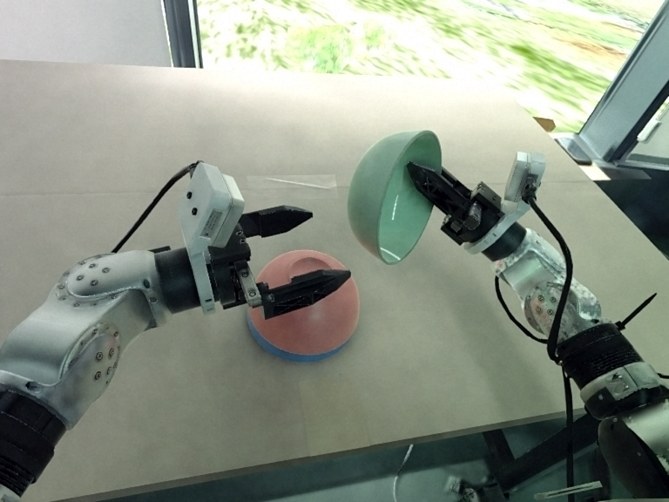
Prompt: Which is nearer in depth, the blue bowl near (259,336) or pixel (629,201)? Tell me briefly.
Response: It's the blue bowl near (259,336).

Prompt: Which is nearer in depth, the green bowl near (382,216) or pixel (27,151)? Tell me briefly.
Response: It's the green bowl near (382,216).

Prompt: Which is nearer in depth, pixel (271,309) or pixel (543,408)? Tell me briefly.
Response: It's pixel (271,309).

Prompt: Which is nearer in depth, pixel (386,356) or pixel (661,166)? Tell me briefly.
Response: It's pixel (386,356).

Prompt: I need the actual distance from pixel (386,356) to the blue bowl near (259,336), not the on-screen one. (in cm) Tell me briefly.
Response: Best guess: 14.9 cm.

